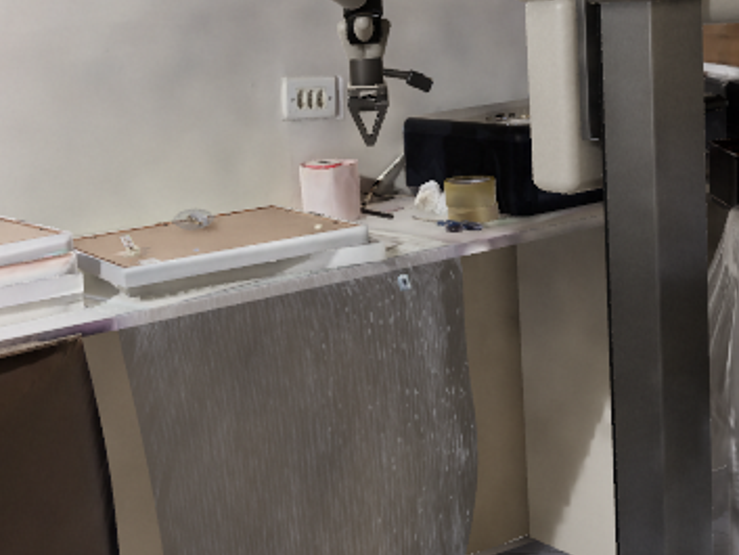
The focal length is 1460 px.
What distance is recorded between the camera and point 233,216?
252.6cm

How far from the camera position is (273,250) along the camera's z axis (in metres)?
2.254

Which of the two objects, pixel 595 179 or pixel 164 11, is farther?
pixel 164 11

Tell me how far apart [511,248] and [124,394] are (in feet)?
3.100

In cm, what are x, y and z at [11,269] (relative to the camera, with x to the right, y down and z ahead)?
(-51.6, -1.2, 207.5)

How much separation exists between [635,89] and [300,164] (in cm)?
86.6

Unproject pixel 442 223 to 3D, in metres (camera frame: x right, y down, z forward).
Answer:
(0.130, -0.097, 2.603)

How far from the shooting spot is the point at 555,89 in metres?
2.113

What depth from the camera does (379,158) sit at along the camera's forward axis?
2908 millimetres

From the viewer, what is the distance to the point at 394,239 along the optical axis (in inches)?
98.06

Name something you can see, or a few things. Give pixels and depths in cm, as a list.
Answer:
- black open-topped bin (735, 189): 255.5 cm

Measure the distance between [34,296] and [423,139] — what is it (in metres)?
0.980

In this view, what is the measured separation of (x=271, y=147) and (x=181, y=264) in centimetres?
63.6

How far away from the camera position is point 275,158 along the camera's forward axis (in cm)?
276.8

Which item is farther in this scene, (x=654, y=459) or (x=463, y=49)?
(x=463, y=49)

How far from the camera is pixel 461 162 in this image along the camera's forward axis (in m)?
2.733

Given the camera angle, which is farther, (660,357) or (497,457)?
(497,457)

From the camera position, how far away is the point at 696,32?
80.17 inches
